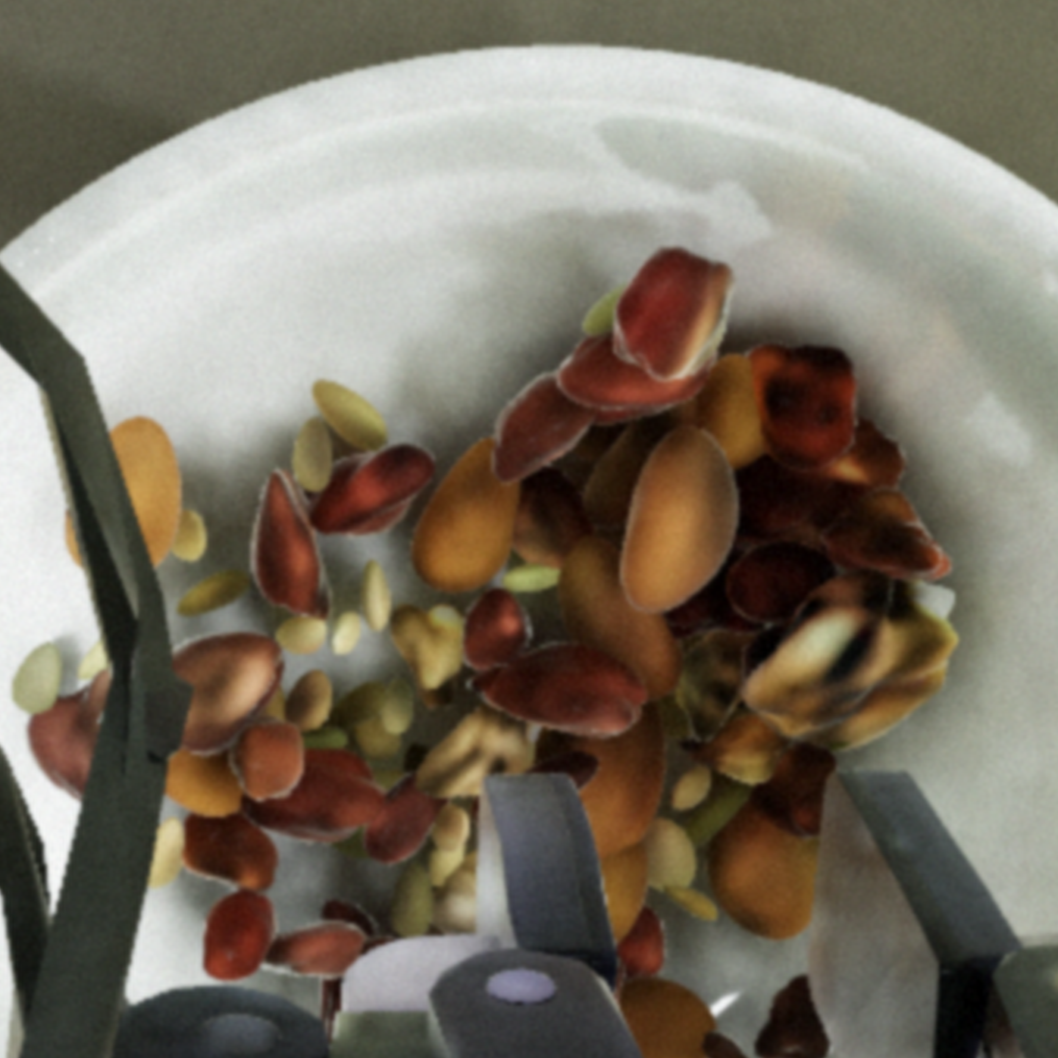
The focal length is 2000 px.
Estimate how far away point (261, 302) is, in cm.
23.0
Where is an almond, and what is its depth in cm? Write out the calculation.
Position in the image: (446, 543)
Edges: (435, 494), (513, 546)
Apparent size = √((513 - 435)² + (546 - 494)²) = 94 px
True size ≈ 1.2 cm
Distance from the camera = focal length · true size / apparent size = 2000 · 1.2 / 94 = 25.5 cm
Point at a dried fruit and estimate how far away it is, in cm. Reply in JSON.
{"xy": [414, 806], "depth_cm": 25.3}
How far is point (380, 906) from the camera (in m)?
0.269
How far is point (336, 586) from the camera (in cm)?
25.3
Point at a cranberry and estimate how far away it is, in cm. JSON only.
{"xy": [815, 464], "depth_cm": 23.5}
